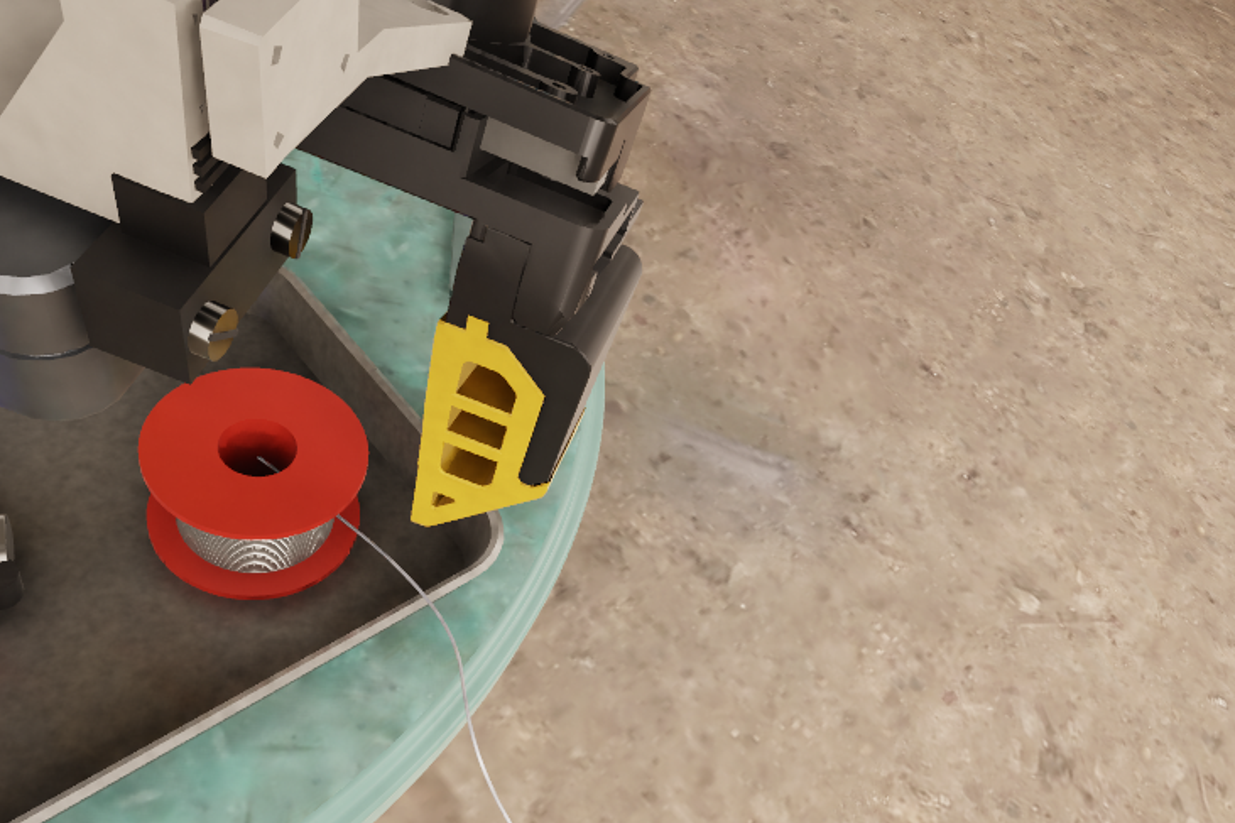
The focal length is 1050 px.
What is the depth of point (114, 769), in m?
0.19
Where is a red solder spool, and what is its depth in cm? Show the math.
Position in the image: (213, 440)
Edge pixels: (253, 368), (253, 599)
Span in the image = 599 - 368 = 231 px
Actual span ~ 5.2 cm
Distance = focal length * actual span / span in the image = 1050 * 5.2 / 231 = 23.6 cm
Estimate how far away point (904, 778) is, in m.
0.82
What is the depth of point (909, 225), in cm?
128.2
